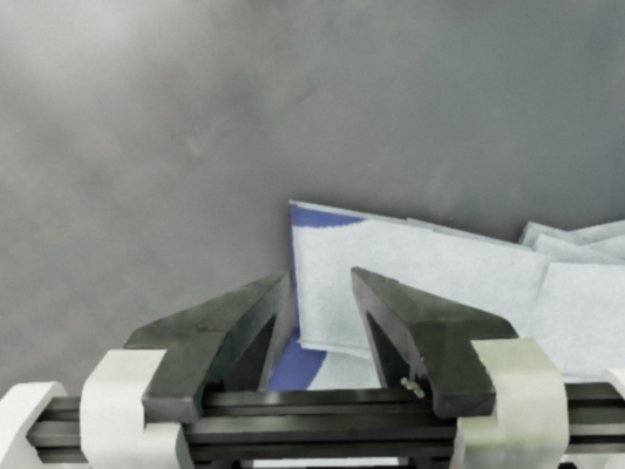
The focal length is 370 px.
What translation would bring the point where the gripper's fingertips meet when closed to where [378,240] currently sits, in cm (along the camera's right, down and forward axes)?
(3.2, -1.4, 3.4)

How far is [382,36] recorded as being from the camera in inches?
6.98

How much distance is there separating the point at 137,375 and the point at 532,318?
0.691 feet

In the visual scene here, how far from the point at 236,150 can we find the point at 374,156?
73 mm

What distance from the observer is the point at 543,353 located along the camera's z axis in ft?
0.26

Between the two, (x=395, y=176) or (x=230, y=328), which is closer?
(x=230, y=328)

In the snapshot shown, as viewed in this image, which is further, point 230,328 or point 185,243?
point 185,243

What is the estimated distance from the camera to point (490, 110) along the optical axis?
0.654 ft

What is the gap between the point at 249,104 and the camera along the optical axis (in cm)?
17.7

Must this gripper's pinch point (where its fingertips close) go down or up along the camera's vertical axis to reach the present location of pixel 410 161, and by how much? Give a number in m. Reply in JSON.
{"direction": "up", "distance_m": 0.058}

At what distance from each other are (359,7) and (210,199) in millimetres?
117

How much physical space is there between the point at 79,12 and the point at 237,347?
6.20 inches

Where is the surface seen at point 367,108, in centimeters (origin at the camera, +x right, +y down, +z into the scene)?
(2.8, -6.4, 18.8)

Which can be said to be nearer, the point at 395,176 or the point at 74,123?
the point at 74,123

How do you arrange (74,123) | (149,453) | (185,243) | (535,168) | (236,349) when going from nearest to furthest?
1. (149,453)
2. (236,349)
3. (74,123)
4. (185,243)
5. (535,168)

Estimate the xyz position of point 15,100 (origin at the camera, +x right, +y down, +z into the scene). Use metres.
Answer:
(-0.131, -0.059, 0.160)

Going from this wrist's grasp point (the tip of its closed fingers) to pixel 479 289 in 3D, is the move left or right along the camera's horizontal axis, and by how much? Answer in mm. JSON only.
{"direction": "right", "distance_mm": 90}

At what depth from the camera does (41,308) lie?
0.19m

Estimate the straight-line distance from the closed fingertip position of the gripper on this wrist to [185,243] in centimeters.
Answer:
7.8

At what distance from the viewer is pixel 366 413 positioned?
8.2cm

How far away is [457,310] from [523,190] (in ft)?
0.51

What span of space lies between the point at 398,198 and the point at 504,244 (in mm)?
65

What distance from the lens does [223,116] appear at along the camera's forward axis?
6.97 inches

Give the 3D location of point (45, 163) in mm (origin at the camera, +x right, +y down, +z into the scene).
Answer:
(-126, -33, 170)

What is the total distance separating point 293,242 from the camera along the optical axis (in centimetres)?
19.6

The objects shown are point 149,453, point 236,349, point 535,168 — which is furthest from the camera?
point 535,168

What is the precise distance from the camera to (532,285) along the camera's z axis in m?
0.20
